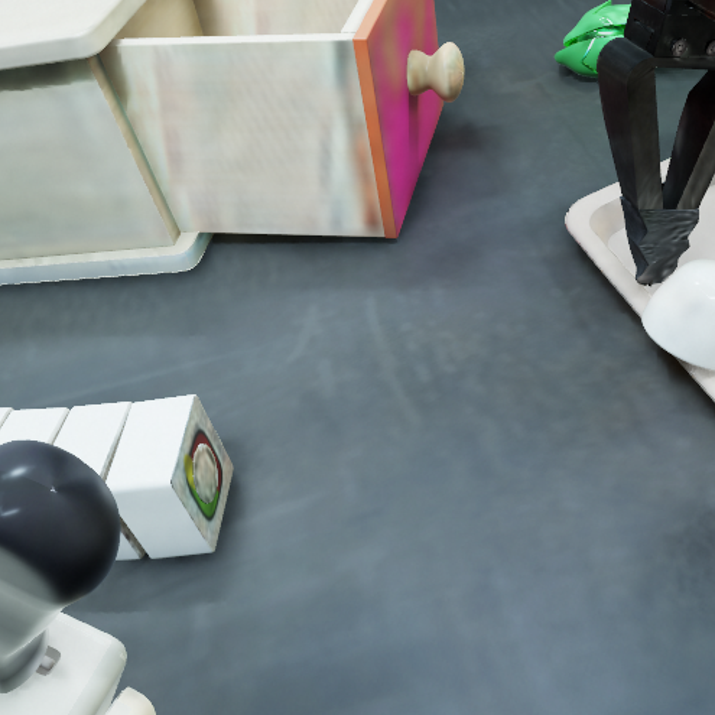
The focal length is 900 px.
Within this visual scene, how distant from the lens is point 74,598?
104mm

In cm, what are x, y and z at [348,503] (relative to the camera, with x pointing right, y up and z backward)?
(-0.3, -4.7, -28.9)

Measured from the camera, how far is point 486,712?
0.743ft

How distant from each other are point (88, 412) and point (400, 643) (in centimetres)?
12.4

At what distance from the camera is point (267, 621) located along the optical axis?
26.4 cm

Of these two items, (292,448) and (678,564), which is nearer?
(678,564)

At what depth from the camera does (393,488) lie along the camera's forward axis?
0.948ft

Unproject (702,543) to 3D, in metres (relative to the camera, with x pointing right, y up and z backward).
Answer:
(0.096, -0.052, -0.246)

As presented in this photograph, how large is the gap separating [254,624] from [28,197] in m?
0.235

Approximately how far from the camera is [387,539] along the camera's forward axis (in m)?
0.275

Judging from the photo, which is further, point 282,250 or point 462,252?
point 282,250

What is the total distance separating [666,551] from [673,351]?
0.208 ft

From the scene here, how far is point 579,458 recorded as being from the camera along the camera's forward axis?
279 mm

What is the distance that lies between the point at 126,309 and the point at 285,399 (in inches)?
4.22

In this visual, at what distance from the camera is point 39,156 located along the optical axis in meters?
0.391

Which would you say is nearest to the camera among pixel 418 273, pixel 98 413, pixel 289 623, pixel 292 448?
pixel 289 623

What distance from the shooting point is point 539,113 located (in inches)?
17.49
